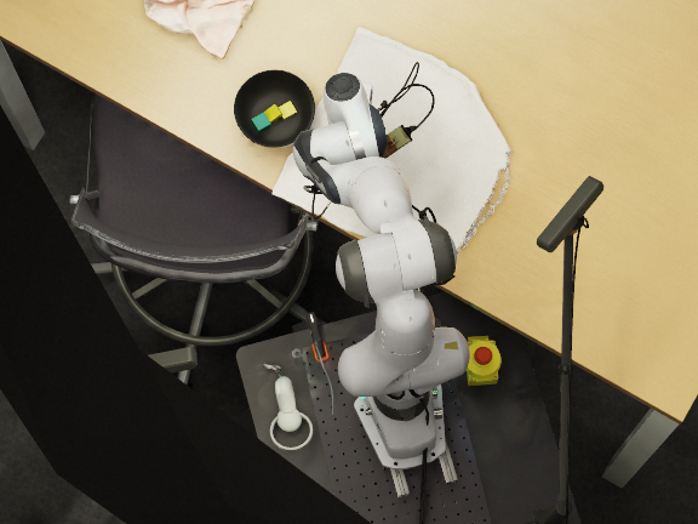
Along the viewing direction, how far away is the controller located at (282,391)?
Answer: About 4.36 meters.
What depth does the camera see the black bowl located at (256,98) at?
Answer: Close to 4.44 meters.
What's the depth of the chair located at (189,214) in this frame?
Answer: The chair located at (189,214) sits about 4.62 meters away.
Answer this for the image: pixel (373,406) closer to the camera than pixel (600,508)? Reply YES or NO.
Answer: YES
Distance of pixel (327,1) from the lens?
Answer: It's 4.50 meters away.
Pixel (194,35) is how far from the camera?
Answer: That's 4.47 meters.
